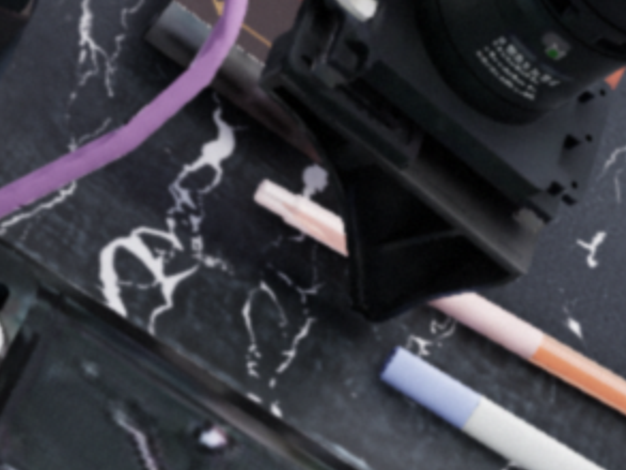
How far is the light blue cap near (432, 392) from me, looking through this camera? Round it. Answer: I'd say 1.5 m.
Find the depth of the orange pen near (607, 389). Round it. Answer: Roughly 1.6 m from the viewpoint.
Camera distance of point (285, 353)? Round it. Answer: I'd say 1.5 m.
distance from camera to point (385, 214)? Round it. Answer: Roughly 1.5 m.
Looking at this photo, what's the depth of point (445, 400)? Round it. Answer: About 1.5 m from the camera.
